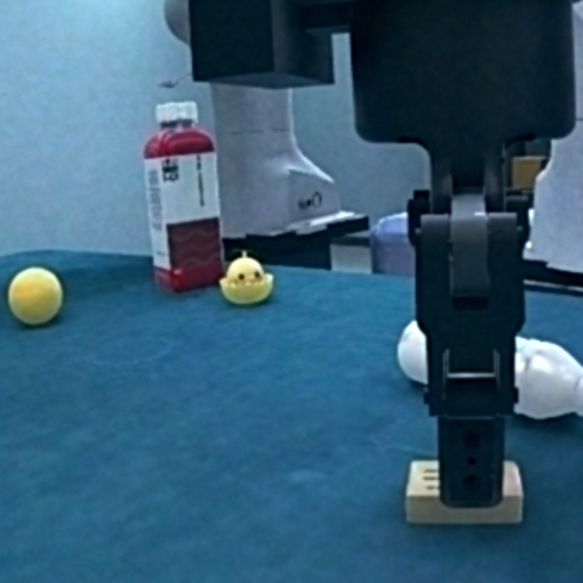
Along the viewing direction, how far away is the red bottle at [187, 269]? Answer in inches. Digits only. 25.6
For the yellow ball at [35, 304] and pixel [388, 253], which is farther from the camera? pixel [388, 253]
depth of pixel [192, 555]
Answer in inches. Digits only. 9.0
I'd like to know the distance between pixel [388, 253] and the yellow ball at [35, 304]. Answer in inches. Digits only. 18.3
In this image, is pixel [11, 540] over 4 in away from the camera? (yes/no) Yes.
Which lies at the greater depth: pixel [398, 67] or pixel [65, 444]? pixel [65, 444]
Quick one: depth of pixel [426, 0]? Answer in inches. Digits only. 6.9
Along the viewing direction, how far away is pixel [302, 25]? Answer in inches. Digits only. 8.3
